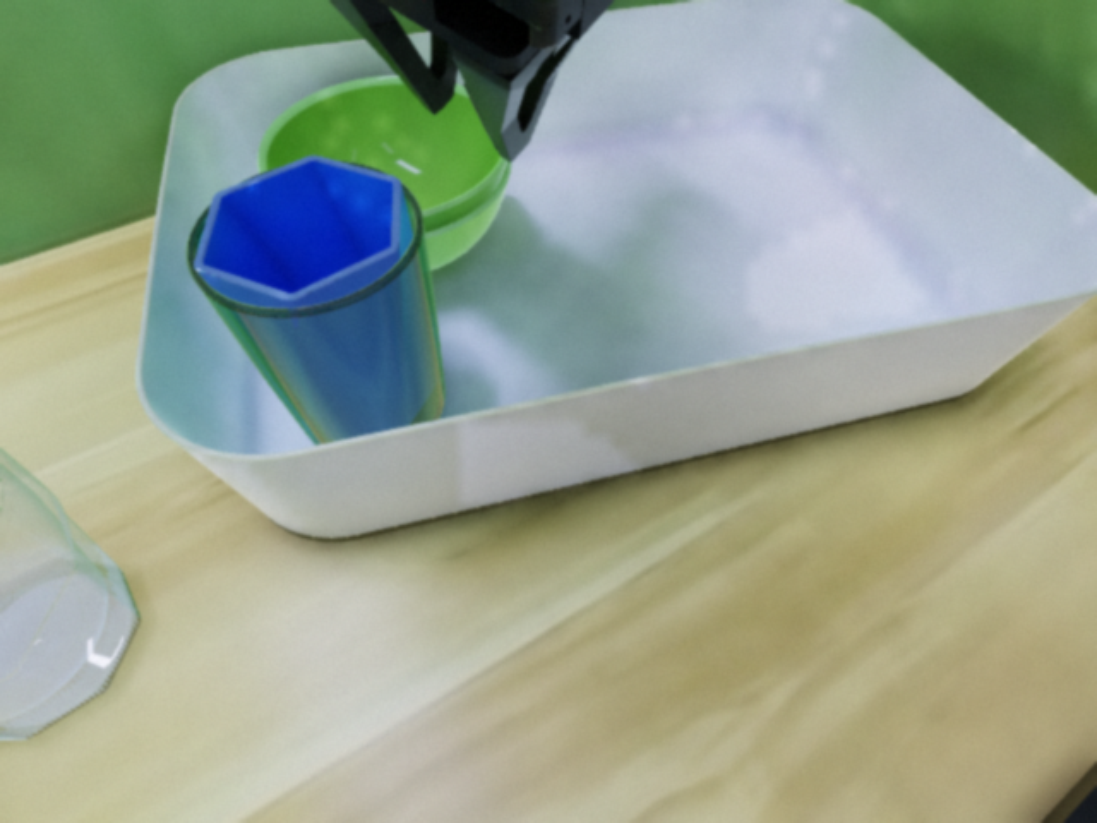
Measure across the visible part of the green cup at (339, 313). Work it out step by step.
Actual size ≈ 6.7 cm
Opposite edges: (229, 329), (435, 300)
Size in pixels = √((435 - 229)² + (329 - 300)²) = 208 px
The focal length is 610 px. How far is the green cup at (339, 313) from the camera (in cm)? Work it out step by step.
Distance from the camera = focal length × actual size / size in pixels = 610 × 6.7 / 208 = 19.6 cm
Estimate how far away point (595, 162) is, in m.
0.391
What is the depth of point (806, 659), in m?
0.224
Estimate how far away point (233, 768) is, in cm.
20.3
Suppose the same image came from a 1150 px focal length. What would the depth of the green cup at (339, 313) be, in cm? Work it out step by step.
Distance from the camera = focal length × actual size / size in pixels = 1150 × 6.7 / 208 = 37.0 cm
